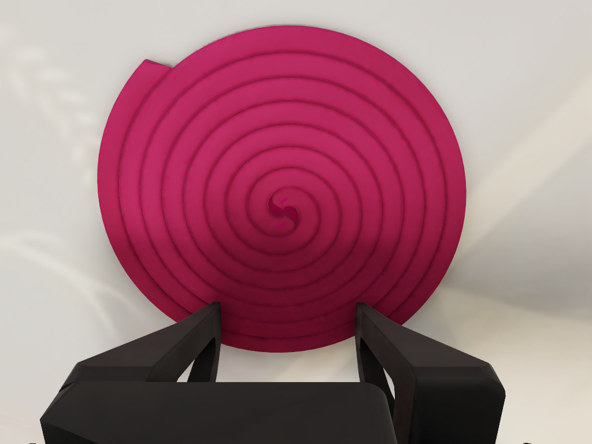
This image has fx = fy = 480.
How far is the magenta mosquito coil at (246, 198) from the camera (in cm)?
16.4
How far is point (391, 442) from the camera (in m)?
0.09
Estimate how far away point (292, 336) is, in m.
0.19
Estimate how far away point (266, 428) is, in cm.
9.4
